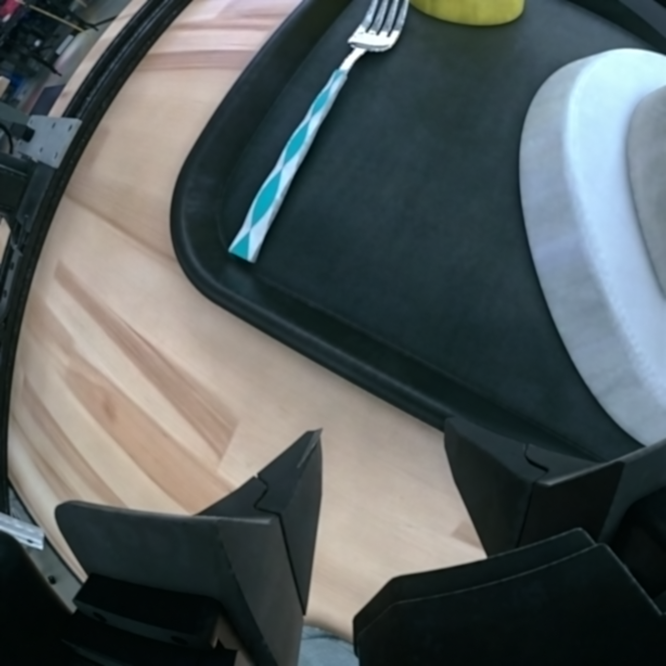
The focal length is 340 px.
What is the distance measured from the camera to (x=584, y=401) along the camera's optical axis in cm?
12.9

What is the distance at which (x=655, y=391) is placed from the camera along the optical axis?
0.10 metres

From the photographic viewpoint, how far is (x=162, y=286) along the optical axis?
19.4cm

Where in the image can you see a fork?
(293, 155)

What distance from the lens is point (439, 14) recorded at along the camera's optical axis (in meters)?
0.14

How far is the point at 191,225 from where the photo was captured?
168 millimetres

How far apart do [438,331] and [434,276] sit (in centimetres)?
2.5

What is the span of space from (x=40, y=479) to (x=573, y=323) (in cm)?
46.7

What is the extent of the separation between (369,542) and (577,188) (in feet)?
0.65

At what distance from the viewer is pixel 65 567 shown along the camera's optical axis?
0.24m

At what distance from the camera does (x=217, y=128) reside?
0.16 meters

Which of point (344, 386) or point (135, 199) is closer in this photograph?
point (344, 386)

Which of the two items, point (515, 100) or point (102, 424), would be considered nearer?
point (515, 100)

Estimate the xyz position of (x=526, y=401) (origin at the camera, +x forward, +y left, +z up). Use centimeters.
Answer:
(13.7, -9.0, -3.2)

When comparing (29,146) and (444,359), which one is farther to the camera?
(29,146)

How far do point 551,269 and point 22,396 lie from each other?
1.500 feet

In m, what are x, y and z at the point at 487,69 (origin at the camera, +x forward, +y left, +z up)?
(0.142, -0.091, 0.155)

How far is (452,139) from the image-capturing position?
148 mm
